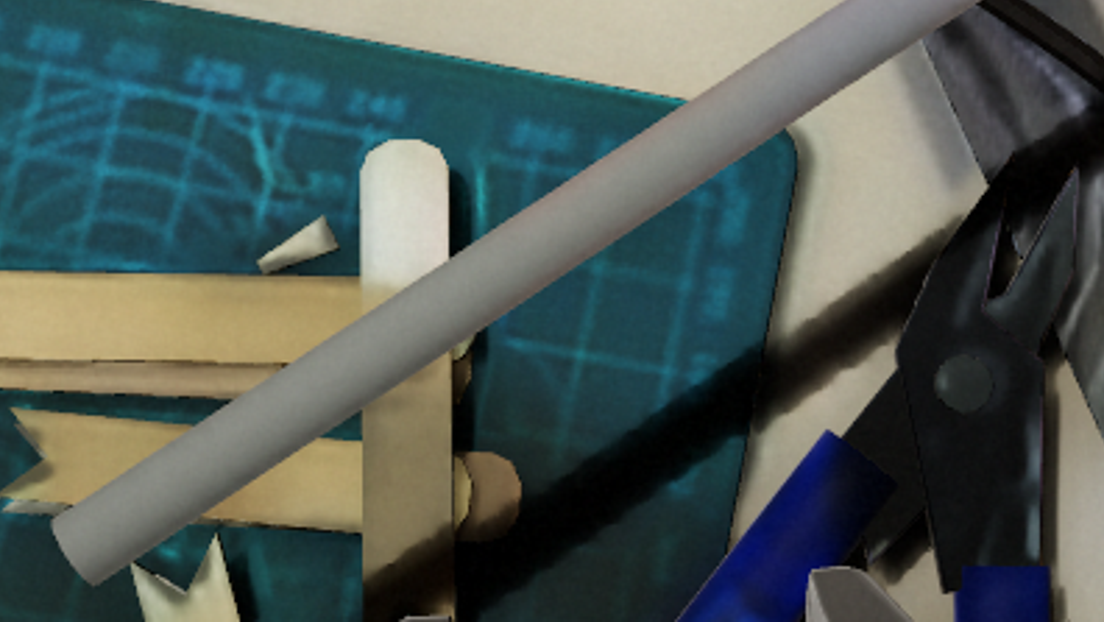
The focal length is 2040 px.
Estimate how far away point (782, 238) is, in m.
0.24
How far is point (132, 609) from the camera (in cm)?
23.2
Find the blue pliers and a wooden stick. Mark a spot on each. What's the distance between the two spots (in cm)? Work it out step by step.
Blue pliers: pixel (910, 461), depth ≈ 22.6 cm
Wooden stick: pixel (494, 486), depth ≈ 23.2 cm
Offset in the image plane ≈ 4.7 cm
Depth offset = 23.2 − 22.6 = 0.6 cm
Distance = √(offset in the image plane² + depth offset²) = √(4.7² + 0.6²) = 4.7 cm
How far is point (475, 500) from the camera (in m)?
0.23
